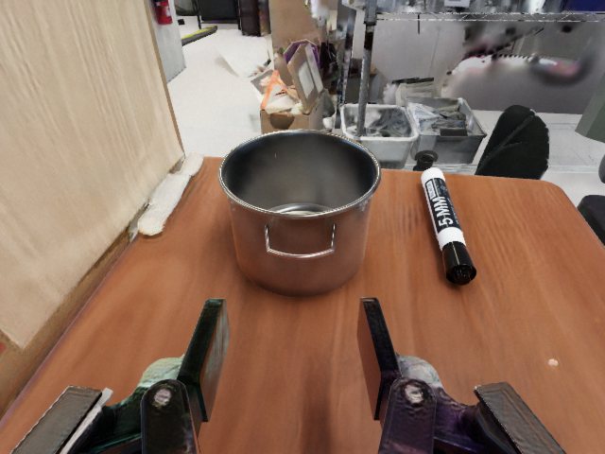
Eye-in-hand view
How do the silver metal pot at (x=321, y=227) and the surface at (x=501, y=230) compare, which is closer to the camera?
The silver metal pot at (x=321, y=227), I think.

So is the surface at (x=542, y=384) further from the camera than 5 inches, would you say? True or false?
true

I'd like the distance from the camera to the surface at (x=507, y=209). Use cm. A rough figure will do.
It's roughly 29 centimeters from the lens.

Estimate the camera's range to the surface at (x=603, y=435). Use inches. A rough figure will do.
I'd say 6 inches.

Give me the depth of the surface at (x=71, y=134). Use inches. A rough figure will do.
8 inches, roughly.

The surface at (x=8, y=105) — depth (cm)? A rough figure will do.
Estimated at 17 centimeters.

